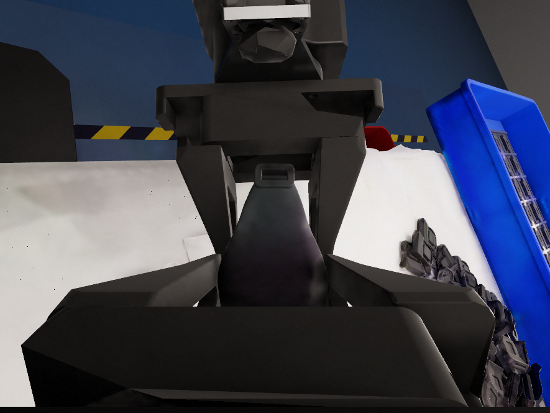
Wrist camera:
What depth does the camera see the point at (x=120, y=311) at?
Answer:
about 7.4 cm
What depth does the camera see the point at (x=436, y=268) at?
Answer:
about 59.2 cm
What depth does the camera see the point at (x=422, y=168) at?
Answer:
about 69.2 cm
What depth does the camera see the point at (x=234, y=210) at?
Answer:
about 22.0 cm
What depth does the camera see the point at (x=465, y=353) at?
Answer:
about 8.1 cm
